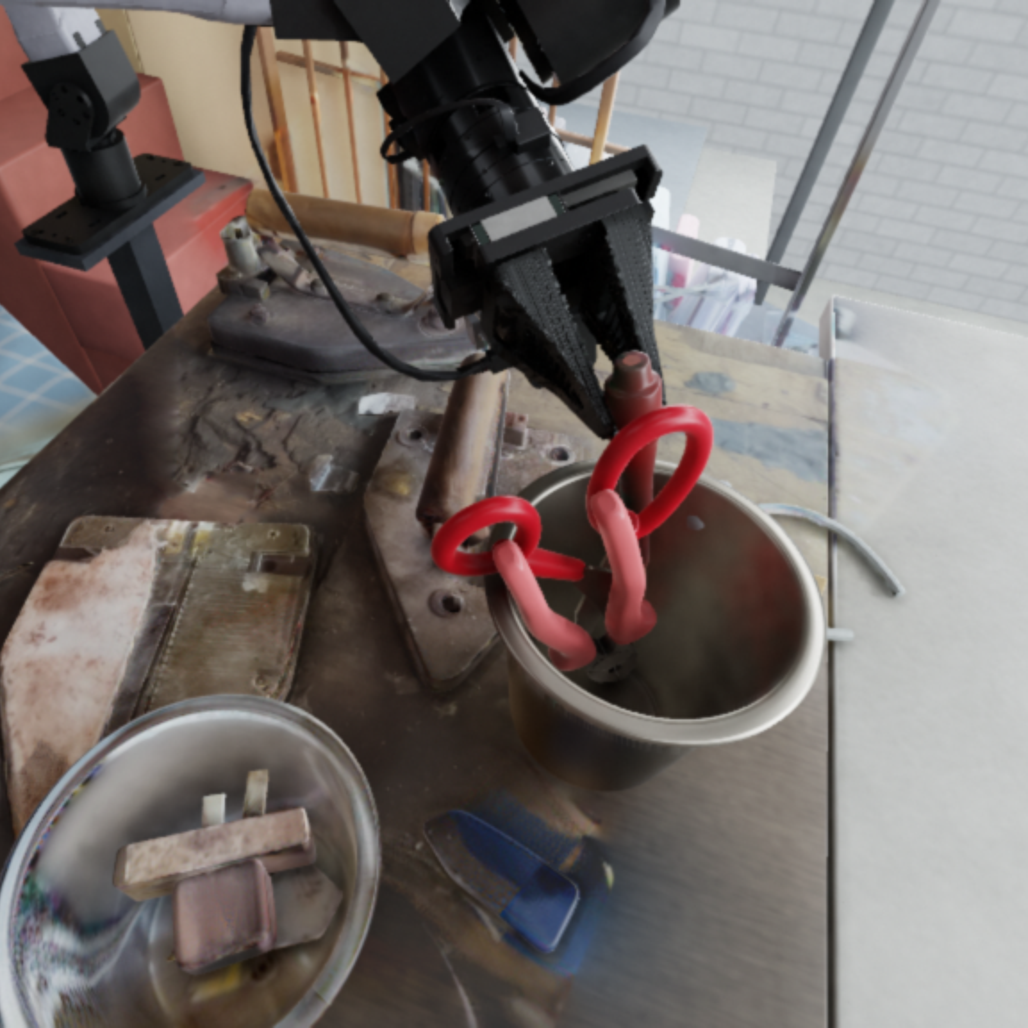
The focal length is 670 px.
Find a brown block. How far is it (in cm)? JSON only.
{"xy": [206, 886], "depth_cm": 26.0}
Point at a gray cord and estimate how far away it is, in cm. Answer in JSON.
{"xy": [771, 509], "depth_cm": 49.8}
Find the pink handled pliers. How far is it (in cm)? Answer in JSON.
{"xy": [620, 536], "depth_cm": 24.0}
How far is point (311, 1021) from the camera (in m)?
0.223
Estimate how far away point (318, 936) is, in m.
0.285
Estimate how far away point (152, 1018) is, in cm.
27.0
